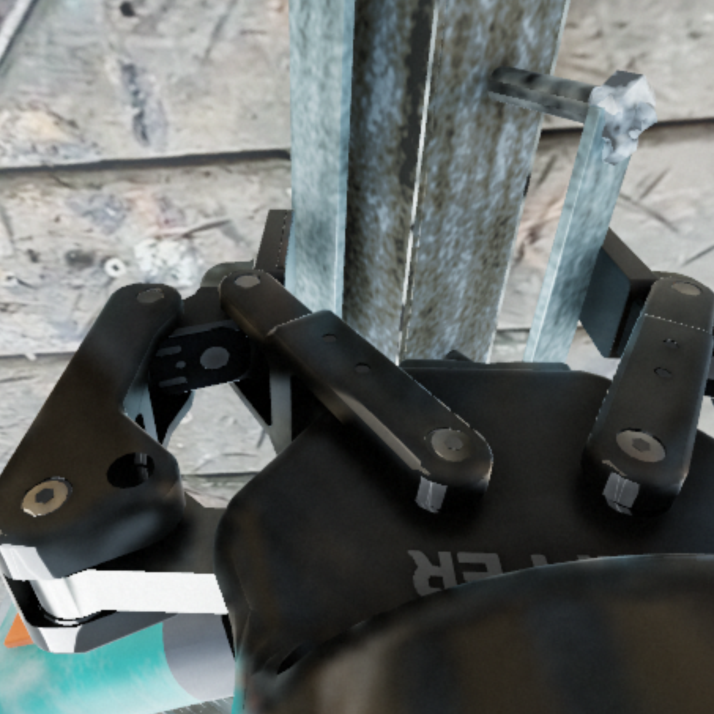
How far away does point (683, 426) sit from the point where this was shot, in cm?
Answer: 8.0 centimeters or so.
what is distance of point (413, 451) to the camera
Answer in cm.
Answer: Somewhere near 7.5 centimeters.
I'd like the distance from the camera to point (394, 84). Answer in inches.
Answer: About 5.0 inches.
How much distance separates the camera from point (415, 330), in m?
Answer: Roughly 0.165 meters from the viewpoint.
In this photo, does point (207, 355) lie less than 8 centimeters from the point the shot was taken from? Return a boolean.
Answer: False
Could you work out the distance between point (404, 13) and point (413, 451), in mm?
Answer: Roughly 96 millimeters in a straight line.
